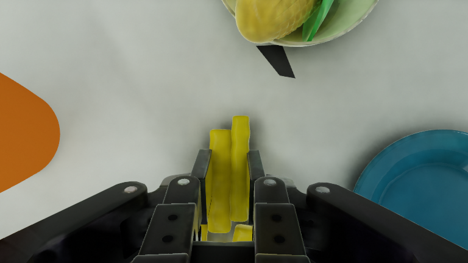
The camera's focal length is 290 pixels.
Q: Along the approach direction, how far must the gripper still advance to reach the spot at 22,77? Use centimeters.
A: 2.8 centimeters or so.
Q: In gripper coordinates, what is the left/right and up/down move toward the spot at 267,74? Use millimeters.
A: You'd move 22 millimeters to the right and 46 millimeters up.
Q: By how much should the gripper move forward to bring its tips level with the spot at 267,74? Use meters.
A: 0.027 meters ahead.
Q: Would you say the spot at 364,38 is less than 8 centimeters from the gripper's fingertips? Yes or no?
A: No
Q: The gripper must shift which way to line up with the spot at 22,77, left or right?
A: The answer is left.
